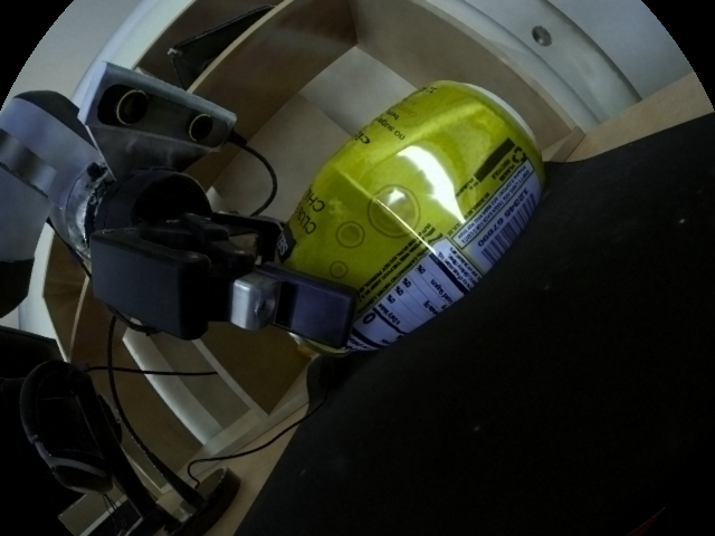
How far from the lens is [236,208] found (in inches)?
21.90

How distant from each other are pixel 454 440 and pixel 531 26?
2.879ft

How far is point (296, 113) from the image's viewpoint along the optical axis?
519 millimetres

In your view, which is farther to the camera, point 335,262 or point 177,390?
point 177,390

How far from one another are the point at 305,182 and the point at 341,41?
1.105 feet

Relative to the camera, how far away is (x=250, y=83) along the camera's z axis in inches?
15.32

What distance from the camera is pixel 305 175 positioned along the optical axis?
1.734 ft

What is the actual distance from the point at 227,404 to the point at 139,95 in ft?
2.41

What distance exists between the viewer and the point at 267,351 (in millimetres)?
455

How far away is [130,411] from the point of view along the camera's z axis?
0.54m

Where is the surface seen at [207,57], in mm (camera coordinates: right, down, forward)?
(-244, -342, 293)

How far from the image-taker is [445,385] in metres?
0.13

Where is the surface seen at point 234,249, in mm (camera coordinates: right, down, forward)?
(-46, -7, 93)

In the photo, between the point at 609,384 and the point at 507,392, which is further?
the point at 507,392

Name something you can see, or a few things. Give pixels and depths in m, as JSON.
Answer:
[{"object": "drink can", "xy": [445, 217], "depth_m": 0.087}]

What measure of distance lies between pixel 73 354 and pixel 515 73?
3.821 feet

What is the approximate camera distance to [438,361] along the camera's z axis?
0.15m

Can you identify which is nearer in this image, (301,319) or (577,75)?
(301,319)
